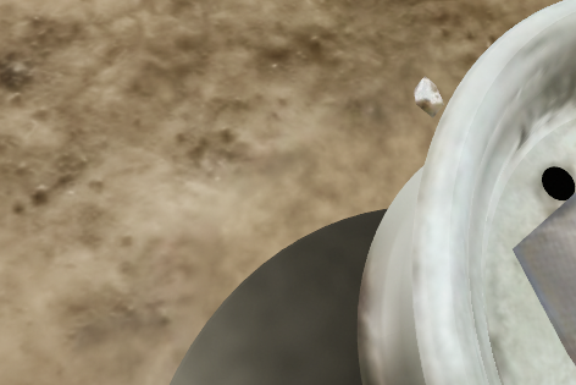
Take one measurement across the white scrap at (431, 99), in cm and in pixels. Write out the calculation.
Actual span ≈ 3.2 cm
Edges: (416, 86), (441, 107)
Span in pixels = √((441 - 416)² + (107 - 86)²) = 33 px
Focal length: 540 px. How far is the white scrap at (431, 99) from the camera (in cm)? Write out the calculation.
Distance = focal length · actual span / span in pixels = 540 · 3.2 / 33 = 52.4 cm
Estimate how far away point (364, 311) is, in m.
0.20
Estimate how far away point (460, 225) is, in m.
0.12
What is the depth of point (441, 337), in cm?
11.3
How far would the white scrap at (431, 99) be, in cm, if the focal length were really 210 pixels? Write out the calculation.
Distance = focal length · actual span / span in pixels = 210 · 3.2 / 33 = 20.4 cm
